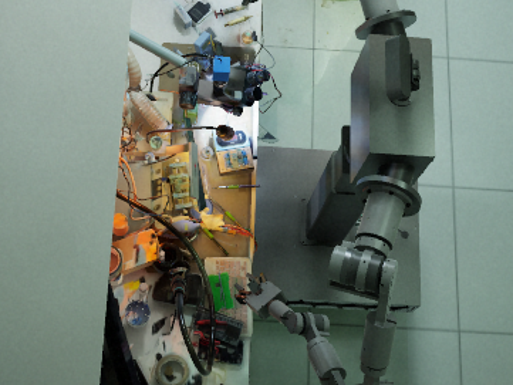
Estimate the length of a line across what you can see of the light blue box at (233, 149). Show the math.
True span ≈ 11.3 cm
Opposite edges: (216, 153), (249, 147)
Span in the image = √((249 − 216)² + (153 − 147)²) = 34 px
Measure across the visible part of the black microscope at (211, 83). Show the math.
True span ≈ 24.9 cm
Opposite edges: (179, 80), (261, 90)
Span in the image = √((261 − 179)² + (90 − 80)²) = 83 px
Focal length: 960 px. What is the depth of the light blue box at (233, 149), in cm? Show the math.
Depth = focal length × true span ÷ span in the image = 960 × 11.3 ÷ 34 = 319.1 cm
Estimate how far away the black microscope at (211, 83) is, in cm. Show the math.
Depth = focal length × true span ÷ span in the image = 960 × 24.9 ÷ 83 = 288.0 cm
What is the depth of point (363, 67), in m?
2.485
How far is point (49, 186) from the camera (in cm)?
229.4
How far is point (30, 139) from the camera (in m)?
2.331
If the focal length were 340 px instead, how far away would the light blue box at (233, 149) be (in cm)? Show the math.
Depth = focal length × true span ÷ span in the image = 340 × 11.3 ÷ 34 = 113.0 cm
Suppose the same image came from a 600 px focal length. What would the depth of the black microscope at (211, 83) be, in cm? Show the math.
Depth = focal length × true span ÷ span in the image = 600 × 24.9 ÷ 83 = 180.0 cm
